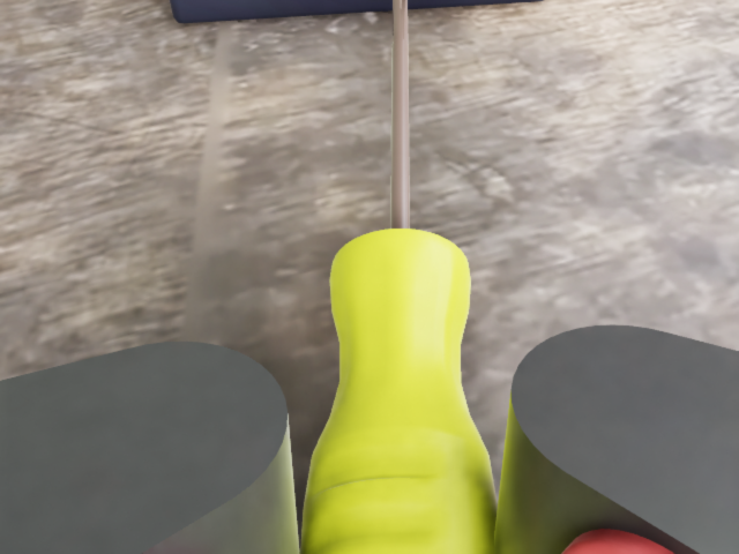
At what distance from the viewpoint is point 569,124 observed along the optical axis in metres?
0.190

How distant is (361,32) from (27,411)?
5.86 inches

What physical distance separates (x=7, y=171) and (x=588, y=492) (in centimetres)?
15.0

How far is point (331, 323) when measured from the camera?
0.521ft

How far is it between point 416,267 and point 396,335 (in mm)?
11

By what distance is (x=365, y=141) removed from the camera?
18.8 cm

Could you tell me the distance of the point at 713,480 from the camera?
3.04 inches

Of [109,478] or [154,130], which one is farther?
[154,130]

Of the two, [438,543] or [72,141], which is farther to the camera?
[72,141]

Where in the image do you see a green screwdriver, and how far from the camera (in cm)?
(431, 481), 9.8 cm

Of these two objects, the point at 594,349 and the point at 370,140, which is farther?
the point at 370,140

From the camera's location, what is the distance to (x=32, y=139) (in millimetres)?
190

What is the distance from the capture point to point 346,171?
182 millimetres

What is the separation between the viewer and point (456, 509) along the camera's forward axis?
3.82 inches

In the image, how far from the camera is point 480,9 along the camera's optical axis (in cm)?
21.6

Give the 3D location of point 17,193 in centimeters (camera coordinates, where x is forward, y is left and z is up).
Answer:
(18.0, 7.3, 1.7)

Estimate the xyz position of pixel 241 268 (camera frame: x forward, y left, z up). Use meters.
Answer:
(0.167, 0.025, 0.002)
